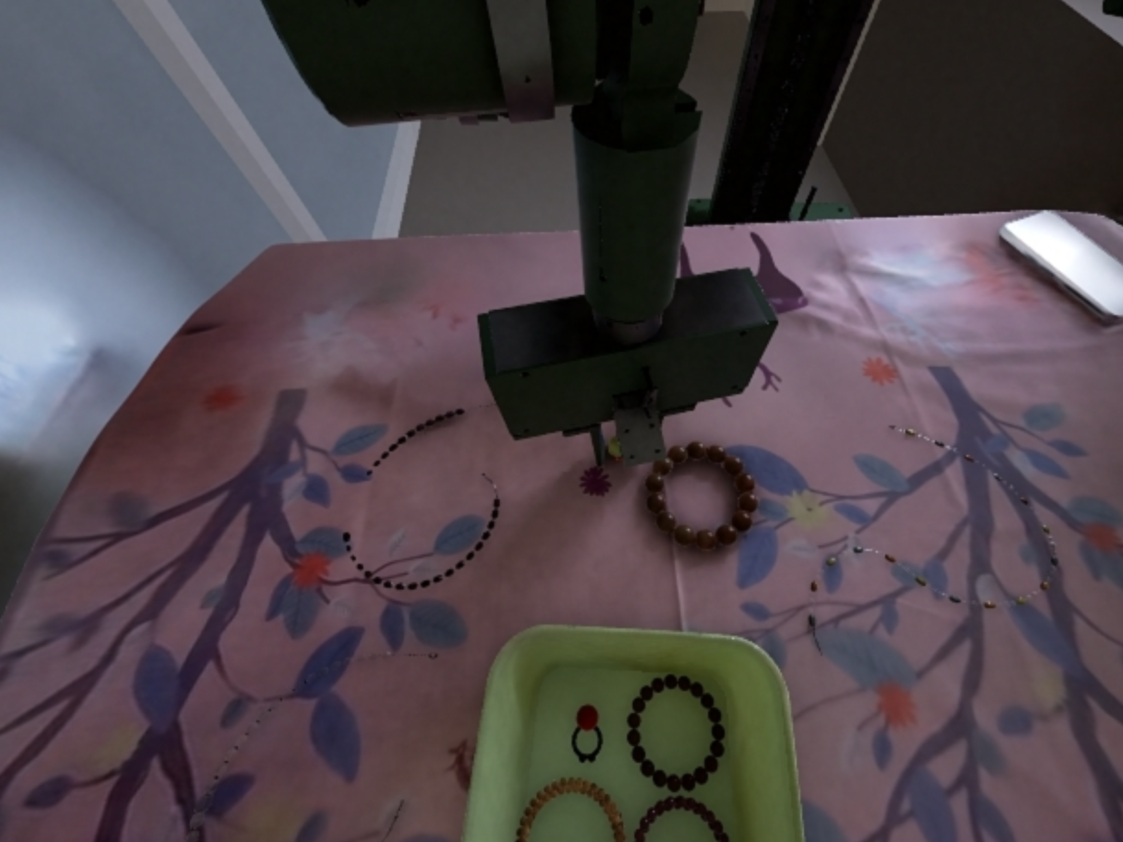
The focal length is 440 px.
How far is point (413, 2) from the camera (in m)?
0.095
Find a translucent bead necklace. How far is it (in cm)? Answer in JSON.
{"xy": [194, 822], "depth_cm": 26.4}
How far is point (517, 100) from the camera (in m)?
0.114
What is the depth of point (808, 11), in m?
0.562
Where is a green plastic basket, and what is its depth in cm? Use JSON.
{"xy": [541, 678], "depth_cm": 30.2}
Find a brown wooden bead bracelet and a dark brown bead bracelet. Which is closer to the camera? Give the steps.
Brown wooden bead bracelet: at (675, 456), depth: about 37.0 cm
Dark brown bead bracelet: at (716, 734), depth: about 28.3 cm
Compare the depths: 28.3 < 37.0
Answer: dark brown bead bracelet
